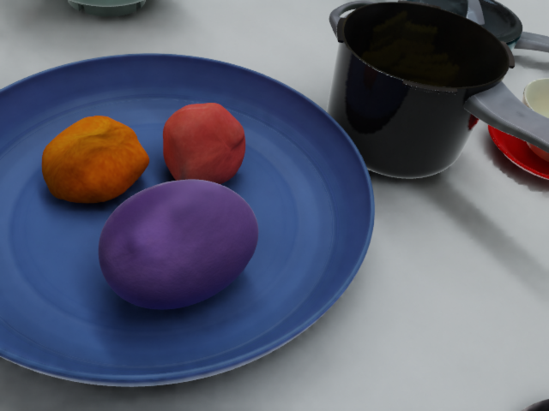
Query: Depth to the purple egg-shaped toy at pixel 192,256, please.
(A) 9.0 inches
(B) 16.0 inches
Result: (A)
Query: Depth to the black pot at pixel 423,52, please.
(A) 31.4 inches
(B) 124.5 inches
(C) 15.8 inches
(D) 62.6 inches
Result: (C)
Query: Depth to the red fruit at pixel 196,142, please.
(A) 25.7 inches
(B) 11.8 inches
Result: (B)
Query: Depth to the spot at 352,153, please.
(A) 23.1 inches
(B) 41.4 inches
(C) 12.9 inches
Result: (C)
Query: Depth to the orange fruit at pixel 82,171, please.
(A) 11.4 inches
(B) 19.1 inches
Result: (A)
